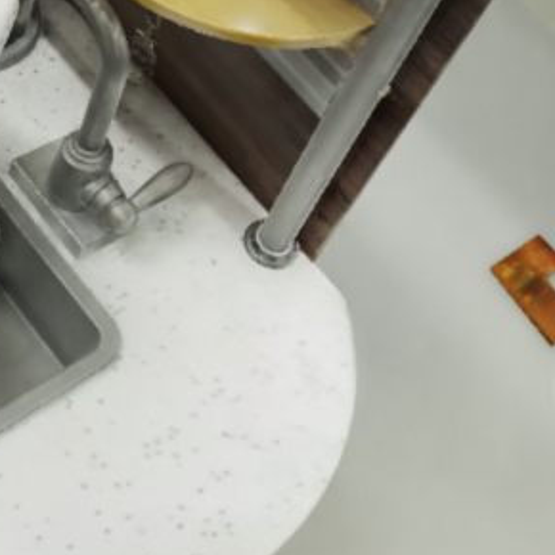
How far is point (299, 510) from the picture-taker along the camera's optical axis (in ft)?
2.474

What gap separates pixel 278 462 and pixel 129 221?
0.198 m

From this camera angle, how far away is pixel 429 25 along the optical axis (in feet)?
2.195

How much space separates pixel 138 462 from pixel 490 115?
1297 mm

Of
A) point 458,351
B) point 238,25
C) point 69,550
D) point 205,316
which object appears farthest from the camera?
point 458,351

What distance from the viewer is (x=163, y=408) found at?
759mm

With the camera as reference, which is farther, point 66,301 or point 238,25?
point 66,301

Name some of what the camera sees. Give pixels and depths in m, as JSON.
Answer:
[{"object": "orange bracket", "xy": [534, 297], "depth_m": 1.681}, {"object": "hanging ornament", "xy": [136, 69], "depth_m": 0.823}, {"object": "faucet", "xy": [96, 22], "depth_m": 0.672}, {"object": "tap lever", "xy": [108, 201], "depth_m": 0.769}]

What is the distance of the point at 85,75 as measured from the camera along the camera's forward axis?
2.916 feet

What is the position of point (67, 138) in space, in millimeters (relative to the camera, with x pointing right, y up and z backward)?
(-147, 97, -760)

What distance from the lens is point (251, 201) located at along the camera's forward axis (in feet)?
2.880

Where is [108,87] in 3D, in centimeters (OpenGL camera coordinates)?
(-11.0, 12.4, -70.2)

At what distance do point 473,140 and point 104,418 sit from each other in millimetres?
1223

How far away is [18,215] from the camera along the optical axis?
797 mm

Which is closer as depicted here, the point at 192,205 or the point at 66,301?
the point at 66,301

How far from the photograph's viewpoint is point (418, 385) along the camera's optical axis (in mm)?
1540

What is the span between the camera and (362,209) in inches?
65.87

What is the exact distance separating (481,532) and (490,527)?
0.018 m
